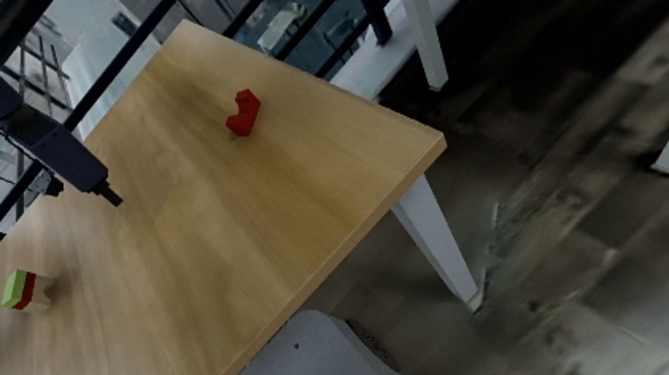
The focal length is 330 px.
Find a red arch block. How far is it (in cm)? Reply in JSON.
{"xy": [239, 119], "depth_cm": 46.6}
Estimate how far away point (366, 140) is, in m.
0.367
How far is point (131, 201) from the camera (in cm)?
59.7
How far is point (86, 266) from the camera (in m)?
0.587
